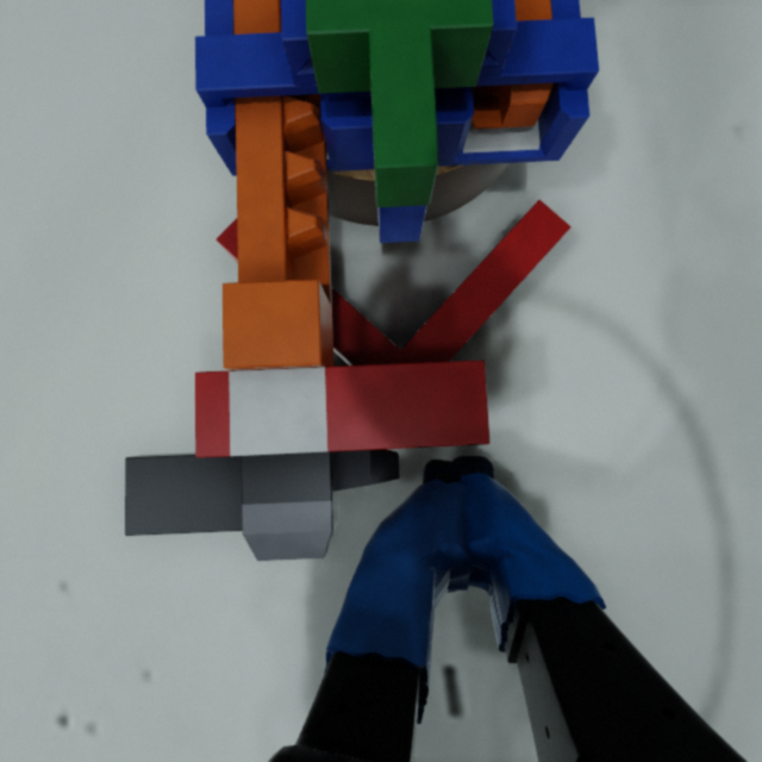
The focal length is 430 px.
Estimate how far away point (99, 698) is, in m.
0.12
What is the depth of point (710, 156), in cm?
13.4
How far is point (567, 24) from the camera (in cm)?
8.7
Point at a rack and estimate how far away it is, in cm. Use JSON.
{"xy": [286, 274], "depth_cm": 8.8}
